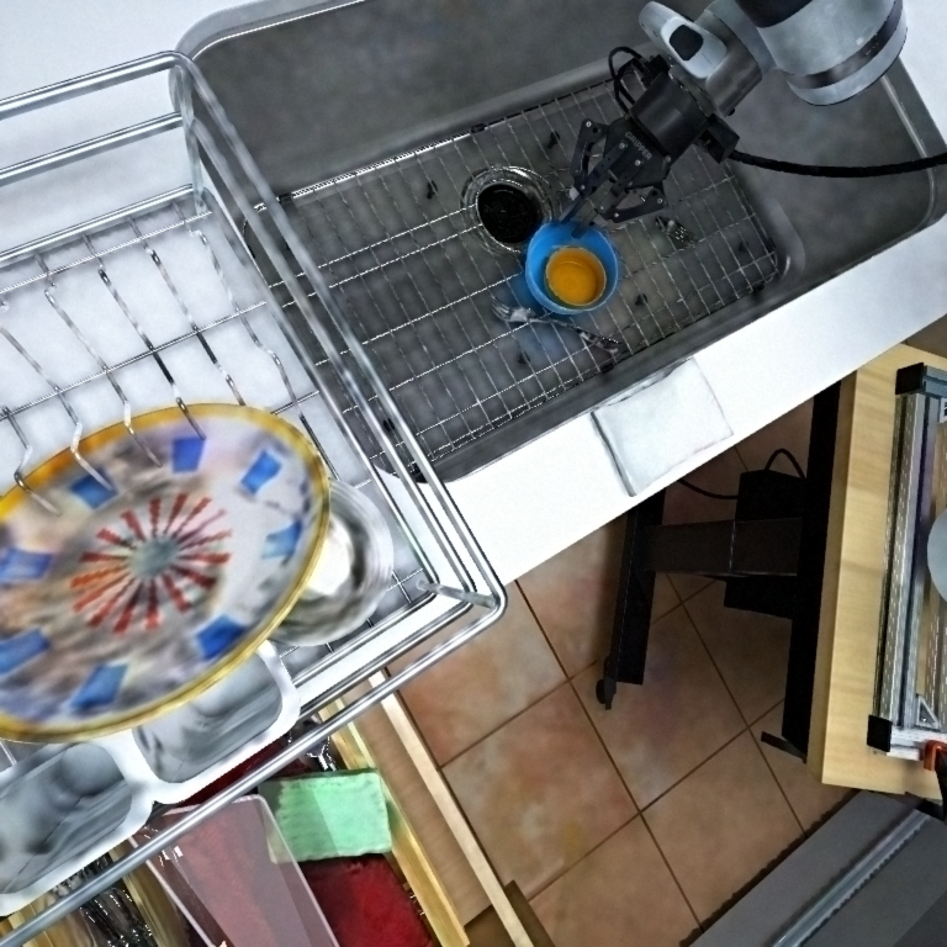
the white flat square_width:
0.070 m
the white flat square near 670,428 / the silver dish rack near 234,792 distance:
0.409 m
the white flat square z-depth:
0.525 m
